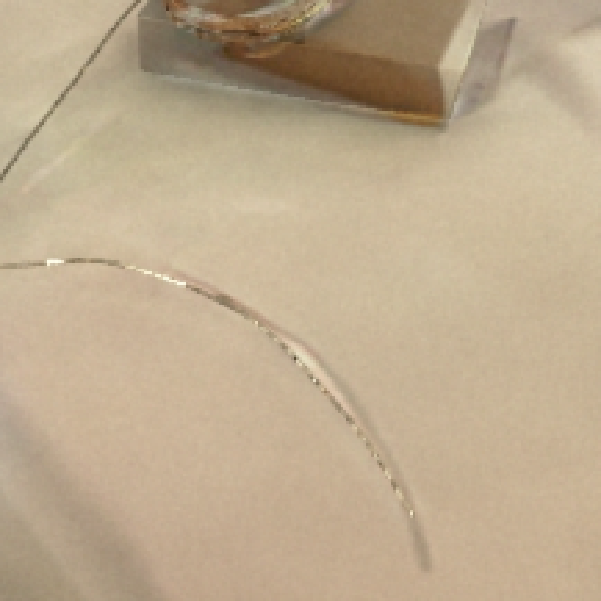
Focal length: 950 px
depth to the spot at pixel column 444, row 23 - 0.267 m
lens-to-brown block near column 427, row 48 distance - 0.261 m
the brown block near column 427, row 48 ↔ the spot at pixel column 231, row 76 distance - 0.060 m
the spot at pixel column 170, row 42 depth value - 0.279 m
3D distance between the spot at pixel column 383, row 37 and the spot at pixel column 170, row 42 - 0.063 m
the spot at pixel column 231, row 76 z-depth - 0.283 m
